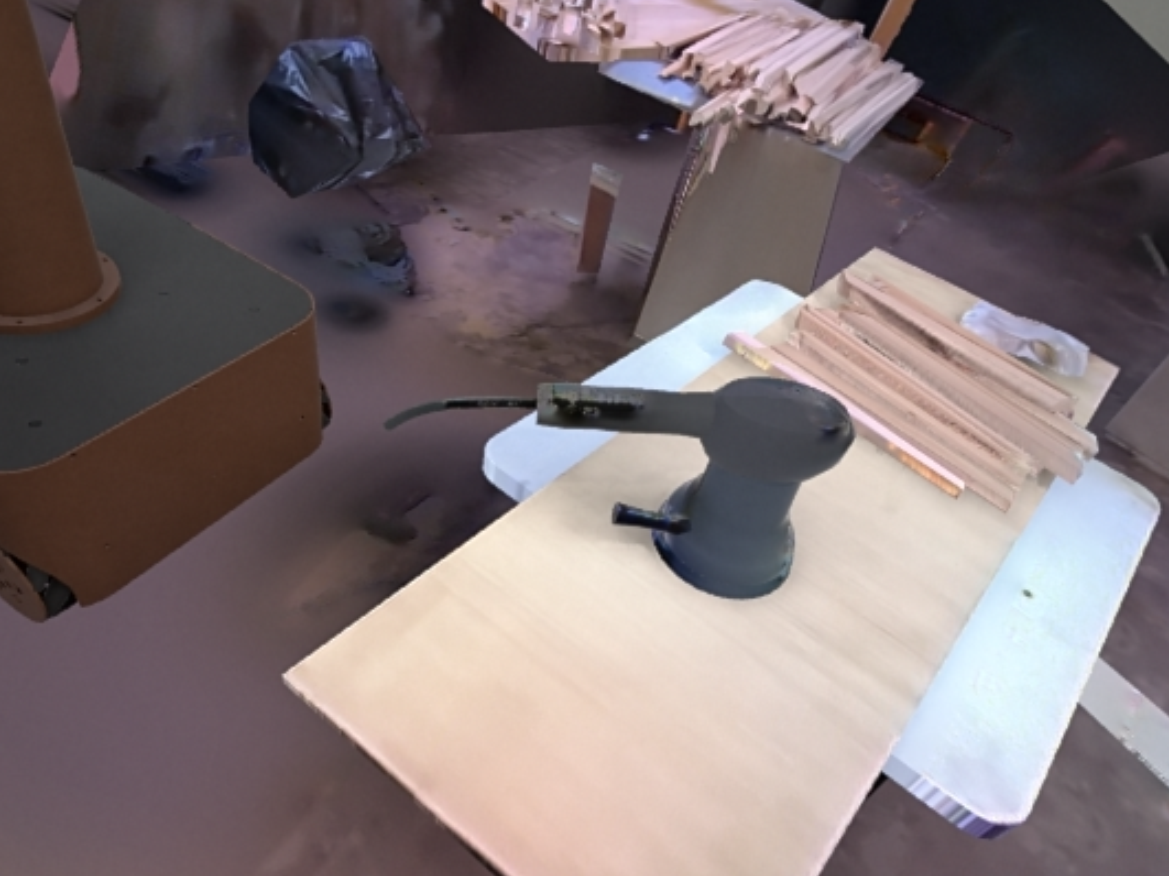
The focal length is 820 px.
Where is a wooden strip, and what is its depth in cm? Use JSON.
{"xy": [945, 452], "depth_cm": 79.0}
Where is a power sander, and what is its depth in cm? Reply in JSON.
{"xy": [709, 516], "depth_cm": 61.6}
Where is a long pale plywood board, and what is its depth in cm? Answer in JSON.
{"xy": [628, 837], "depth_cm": 49.3}
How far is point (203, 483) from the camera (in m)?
1.014
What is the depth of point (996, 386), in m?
0.883
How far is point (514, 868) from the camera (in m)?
0.469
